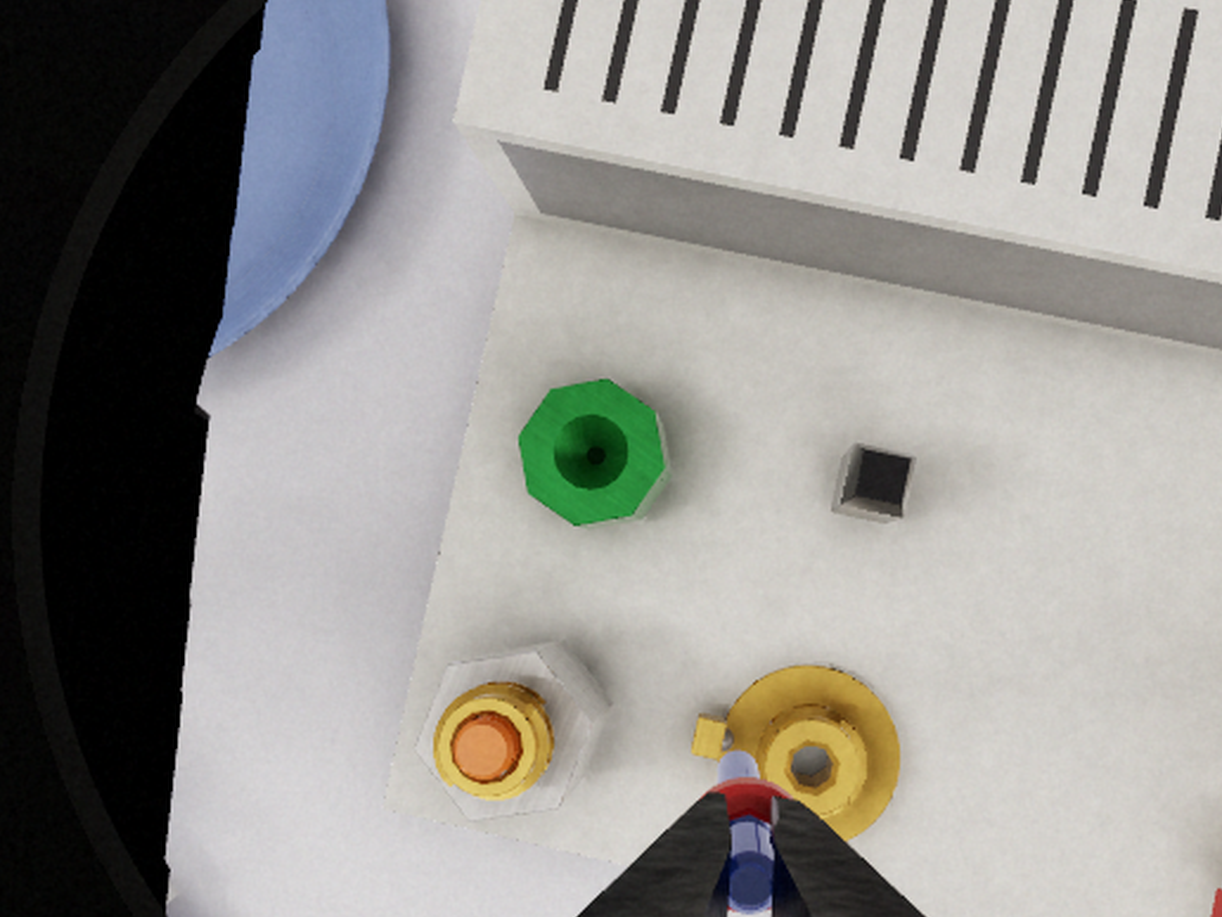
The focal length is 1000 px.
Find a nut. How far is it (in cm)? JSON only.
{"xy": [583, 422], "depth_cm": 22.9}
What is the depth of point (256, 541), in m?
0.298
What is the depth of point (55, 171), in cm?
1.5
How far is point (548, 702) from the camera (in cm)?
21.4
